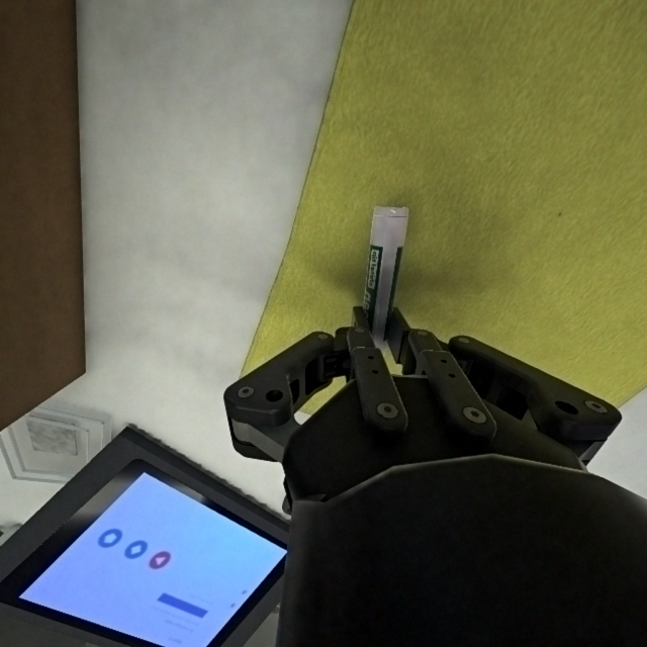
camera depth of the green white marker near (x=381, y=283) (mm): 141
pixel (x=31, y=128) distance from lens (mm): 128
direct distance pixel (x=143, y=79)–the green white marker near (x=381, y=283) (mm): 175
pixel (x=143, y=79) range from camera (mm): 138
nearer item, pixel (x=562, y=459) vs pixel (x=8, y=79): pixel (x=562, y=459)
